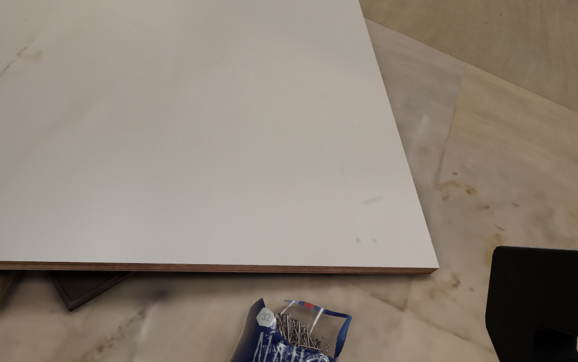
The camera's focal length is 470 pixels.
which is deeper pixel (44, 169) or pixel (294, 76)
Answer in a sentence.
Of pixel (44, 169) and pixel (294, 76), the one farther from the camera is pixel (294, 76).
Which is farther out, pixel (0, 228) or pixel (565, 195)? Answer in a sentence.
Comparing pixel (0, 228) with pixel (565, 195), the object at greater depth is pixel (565, 195).
Pixel (134, 58) — depth, in mm? Answer in a sentence.
The depth of pixel (134, 58) is 588 mm.
How far does the camera sit from pixel (337, 261), in mm? Answer in a sentence.
The z-distance from the camera to pixel (337, 261) is 527 mm.
